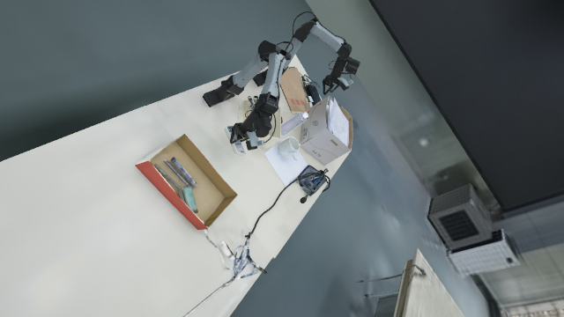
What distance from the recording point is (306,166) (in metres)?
2.053

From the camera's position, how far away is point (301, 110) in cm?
230.2

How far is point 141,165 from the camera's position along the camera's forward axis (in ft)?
4.151

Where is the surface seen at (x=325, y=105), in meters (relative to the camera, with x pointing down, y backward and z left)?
(-0.322, -2.117, -0.264)

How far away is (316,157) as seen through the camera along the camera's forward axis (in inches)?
84.82

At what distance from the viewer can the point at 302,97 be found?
2384mm

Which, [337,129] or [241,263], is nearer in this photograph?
[241,263]

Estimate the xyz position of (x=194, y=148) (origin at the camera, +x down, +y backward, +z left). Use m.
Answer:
(-0.041, -1.432, 0.358)

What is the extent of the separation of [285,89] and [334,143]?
50.1 centimetres

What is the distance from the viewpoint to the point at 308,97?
239.4cm

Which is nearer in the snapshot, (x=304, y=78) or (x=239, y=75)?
(x=239, y=75)

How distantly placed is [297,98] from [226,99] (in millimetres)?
685

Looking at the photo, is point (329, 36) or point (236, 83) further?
point (329, 36)

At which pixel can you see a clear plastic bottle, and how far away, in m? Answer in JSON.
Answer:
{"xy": [287, 128], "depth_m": 1.893}

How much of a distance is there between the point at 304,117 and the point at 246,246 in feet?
2.431

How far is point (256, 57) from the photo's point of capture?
5.072 feet

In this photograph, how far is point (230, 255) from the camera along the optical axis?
137.6 centimetres

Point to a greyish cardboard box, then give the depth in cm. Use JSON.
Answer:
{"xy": [318, 144], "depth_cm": 207.6}

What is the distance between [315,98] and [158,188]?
1437 mm

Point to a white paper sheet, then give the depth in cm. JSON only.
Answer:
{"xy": [287, 173], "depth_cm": 190.1}
